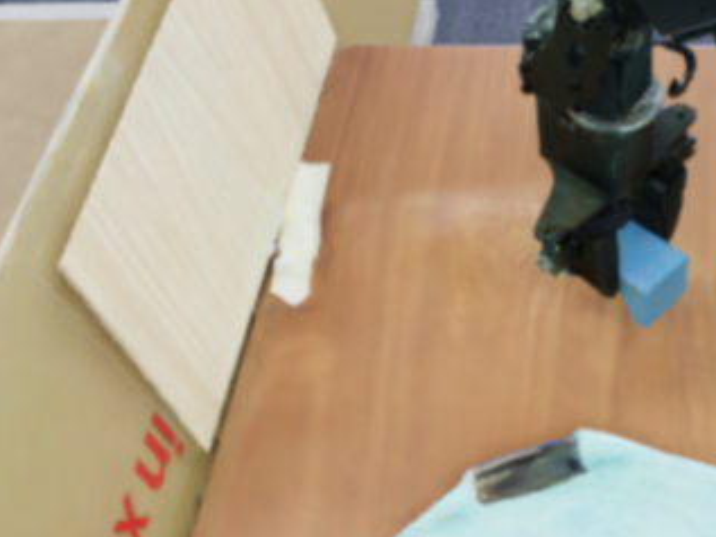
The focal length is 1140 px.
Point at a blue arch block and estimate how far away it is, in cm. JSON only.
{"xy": [647, 280], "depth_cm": 53.1}
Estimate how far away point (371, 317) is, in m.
0.612
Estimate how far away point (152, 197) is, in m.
0.530
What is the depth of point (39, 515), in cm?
45.6
